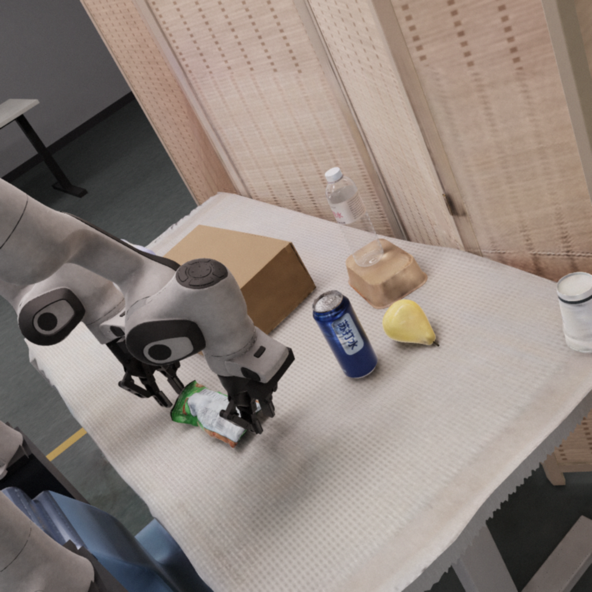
- Depth of the yellow pear at pixel (415, 326) from the viewer (metres)?
- About 1.20 m.
- Find the depth of the blue drink can at pixel (361, 363). I need it in metres.
- About 1.20 m.
- Which sits closer to the camera, the spot at pixel (502, 26) or the light brown container at pixel (394, 264), in this frame?
- The spot at pixel (502, 26).
- Camera-to-spot at pixel (293, 414) range (metres)?
- About 1.23 m.
